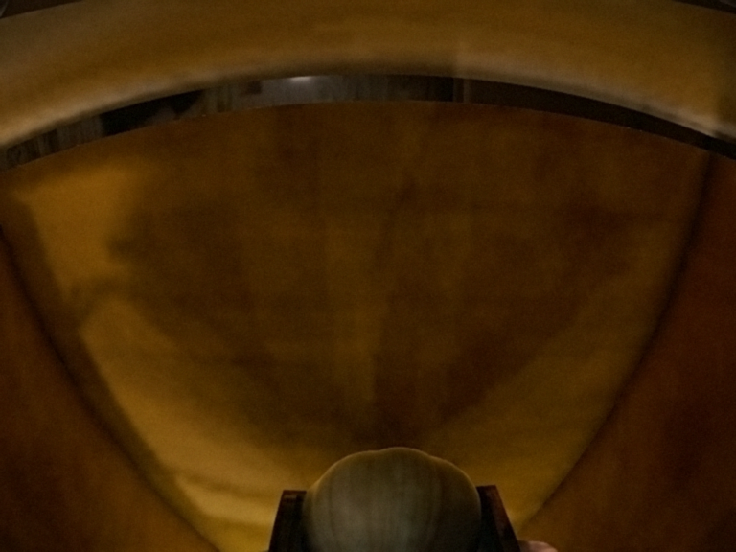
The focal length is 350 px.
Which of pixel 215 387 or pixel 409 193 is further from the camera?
pixel 215 387

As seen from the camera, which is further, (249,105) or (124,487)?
(249,105)

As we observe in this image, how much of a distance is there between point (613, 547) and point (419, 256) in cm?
15.1

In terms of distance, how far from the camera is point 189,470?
0.140m

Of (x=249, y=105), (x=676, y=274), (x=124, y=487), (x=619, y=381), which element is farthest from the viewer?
(x=249, y=105)

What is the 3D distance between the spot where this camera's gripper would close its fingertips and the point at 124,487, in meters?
0.144

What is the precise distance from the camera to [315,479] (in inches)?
5.37

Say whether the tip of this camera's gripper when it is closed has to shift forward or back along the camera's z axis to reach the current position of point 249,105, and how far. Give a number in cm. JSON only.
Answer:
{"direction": "forward", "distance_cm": 61.6}

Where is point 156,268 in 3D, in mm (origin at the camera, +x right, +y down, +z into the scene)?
(-58, -2, 85)

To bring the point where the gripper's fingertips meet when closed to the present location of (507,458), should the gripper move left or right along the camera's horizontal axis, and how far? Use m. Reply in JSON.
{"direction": "right", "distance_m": 0.052}

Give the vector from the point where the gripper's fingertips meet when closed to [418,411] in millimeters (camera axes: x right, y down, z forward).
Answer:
(9, -33, 6)

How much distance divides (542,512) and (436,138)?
0.701ft

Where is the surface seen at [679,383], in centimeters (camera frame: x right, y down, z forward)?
(10.3, 3.6, 8.0)

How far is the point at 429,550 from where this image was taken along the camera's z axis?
0.229 feet

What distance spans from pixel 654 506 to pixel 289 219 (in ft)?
0.507

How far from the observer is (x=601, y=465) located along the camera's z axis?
0.383 ft

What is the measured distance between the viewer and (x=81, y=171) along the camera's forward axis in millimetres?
70

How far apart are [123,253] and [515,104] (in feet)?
1.353

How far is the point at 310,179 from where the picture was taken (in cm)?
7.4

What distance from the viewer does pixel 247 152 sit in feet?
0.232

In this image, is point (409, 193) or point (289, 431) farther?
point (289, 431)

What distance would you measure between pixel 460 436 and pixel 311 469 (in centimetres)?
6.3

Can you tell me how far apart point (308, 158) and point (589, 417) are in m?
0.142

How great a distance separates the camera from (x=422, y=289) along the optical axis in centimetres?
8.8

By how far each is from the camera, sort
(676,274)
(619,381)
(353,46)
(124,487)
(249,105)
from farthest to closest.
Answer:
(249,105)
(124,487)
(619,381)
(676,274)
(353,46)

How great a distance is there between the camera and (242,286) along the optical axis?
87 mm

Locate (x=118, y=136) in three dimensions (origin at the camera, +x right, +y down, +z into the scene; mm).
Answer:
(-61, -34, 67)
